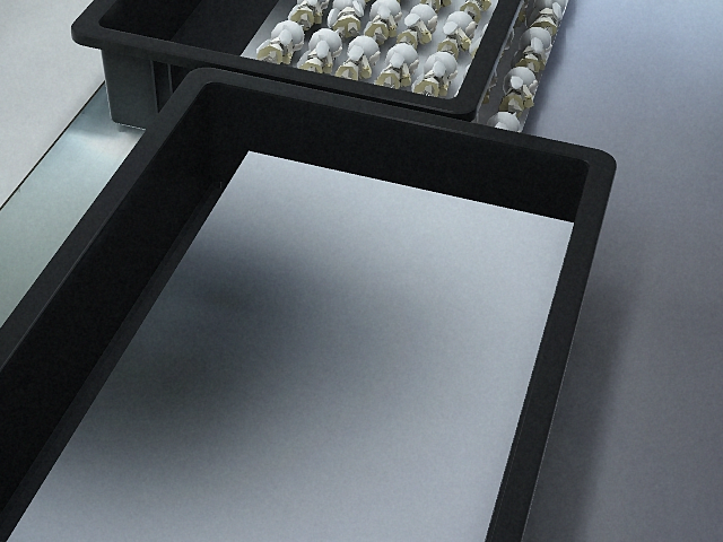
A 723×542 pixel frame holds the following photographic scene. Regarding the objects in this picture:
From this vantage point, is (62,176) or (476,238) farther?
(62,176)

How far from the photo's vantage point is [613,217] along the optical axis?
1.042m

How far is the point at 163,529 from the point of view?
0.706 meters

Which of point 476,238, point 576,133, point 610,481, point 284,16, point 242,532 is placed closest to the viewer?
point 242,532

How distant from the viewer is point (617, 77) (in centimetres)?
119.3

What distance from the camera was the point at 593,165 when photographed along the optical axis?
3.062 feet

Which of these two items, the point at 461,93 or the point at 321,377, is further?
the point at 461,93

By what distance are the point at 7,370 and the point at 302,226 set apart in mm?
227

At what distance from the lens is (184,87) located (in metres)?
0.977

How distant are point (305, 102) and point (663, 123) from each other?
33.8 cm

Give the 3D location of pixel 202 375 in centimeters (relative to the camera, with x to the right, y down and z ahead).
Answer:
(-9.2, 6.1, 79.2)

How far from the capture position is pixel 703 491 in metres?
0.838

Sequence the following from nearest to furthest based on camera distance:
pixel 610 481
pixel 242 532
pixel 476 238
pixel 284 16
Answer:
pixel 242 532 < pixel 610 481 < pixel 476 238 < pixel 284 16

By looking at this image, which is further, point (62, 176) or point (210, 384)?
point (62, 176)

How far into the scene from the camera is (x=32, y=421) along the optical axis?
807mm

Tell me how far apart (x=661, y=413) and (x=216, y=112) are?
384mm

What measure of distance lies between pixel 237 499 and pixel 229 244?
211mm

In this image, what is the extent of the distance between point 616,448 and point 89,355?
0.340 metres

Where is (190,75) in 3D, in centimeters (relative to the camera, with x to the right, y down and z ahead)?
(-12.4, -14.2, 99.0)

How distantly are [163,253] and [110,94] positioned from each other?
0.583 feet

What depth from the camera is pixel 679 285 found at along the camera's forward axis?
985 millimetres

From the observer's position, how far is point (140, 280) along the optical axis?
93.3 cm

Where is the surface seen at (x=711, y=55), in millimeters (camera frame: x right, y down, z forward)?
(316, -194, 1229)
